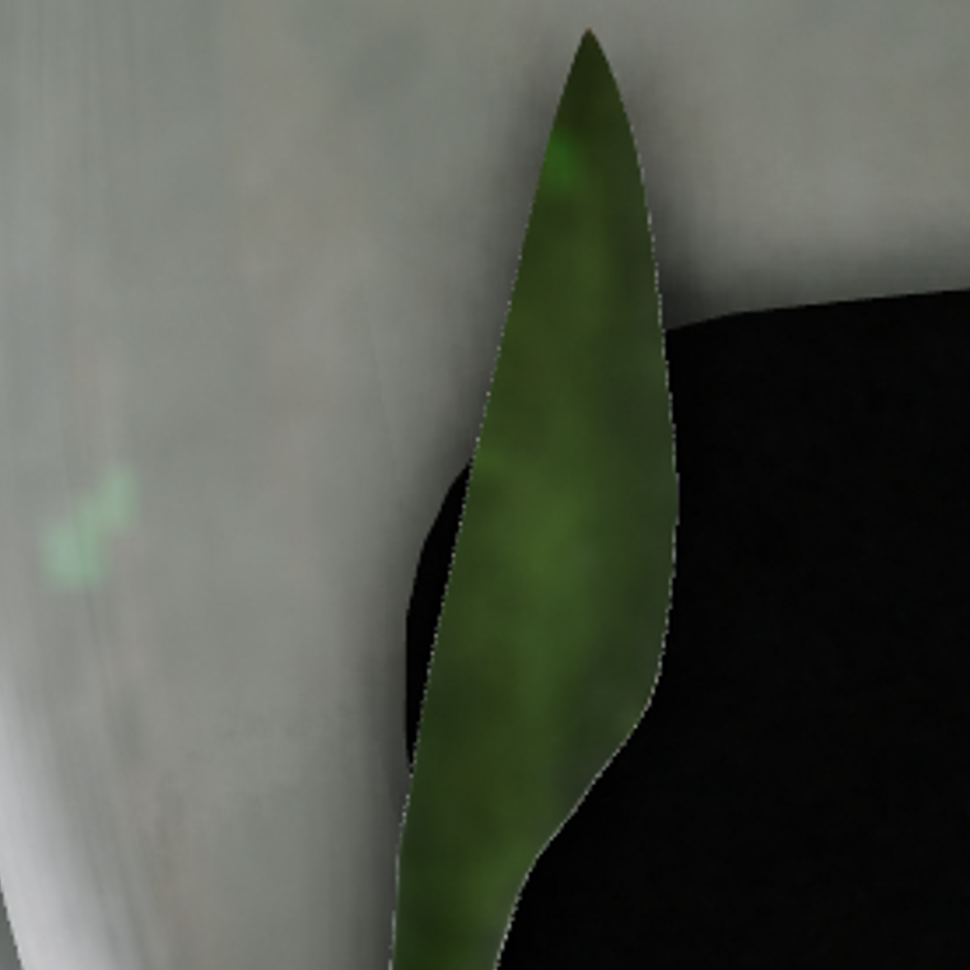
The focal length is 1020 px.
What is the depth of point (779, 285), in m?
0.11
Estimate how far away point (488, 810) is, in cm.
9.0
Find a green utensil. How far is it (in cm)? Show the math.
Location: (583, 386)
Opposite edges: (420, 730), (605, 770)
Size in the image = √((605 - 420)² + (770 - 730)²) = 189 px
Physical size ≈ 1.8 cm
Depth = focal length × physical size / size in the image = 1020 × 1.8 / 189 = 9.7 cm
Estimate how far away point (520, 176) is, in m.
0.11
